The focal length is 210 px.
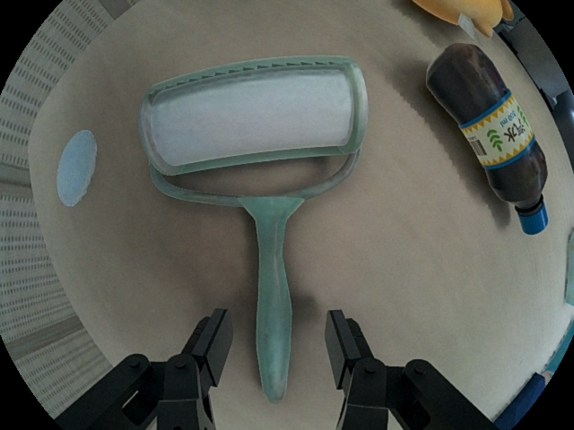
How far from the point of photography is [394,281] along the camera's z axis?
0.398ft

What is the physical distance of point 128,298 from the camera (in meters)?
0.120

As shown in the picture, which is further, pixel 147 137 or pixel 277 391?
pixel 277 391

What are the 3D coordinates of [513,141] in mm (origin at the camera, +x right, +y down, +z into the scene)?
(144, -47, 75)

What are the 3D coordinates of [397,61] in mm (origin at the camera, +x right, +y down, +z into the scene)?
(91, -126, 127)

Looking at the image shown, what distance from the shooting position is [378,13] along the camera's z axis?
13.0 cm

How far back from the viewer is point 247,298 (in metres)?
0.121

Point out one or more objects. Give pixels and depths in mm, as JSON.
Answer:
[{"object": "dark cola bottle", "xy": [525, 170], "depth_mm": 75}, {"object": "green lint roller", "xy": [208, 111], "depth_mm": 77}]

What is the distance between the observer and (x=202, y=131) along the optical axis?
0.267ft

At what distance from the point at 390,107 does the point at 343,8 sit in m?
0.121

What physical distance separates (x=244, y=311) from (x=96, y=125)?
0.200 m

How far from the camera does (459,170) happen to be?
124mm

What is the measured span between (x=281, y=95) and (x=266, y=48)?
93 millimetres

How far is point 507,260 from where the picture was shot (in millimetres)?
121

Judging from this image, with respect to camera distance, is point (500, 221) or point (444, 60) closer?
point (444, 60)

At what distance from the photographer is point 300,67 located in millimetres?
79

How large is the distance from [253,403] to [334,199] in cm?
16.2

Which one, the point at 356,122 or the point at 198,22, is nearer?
the point at 356,122
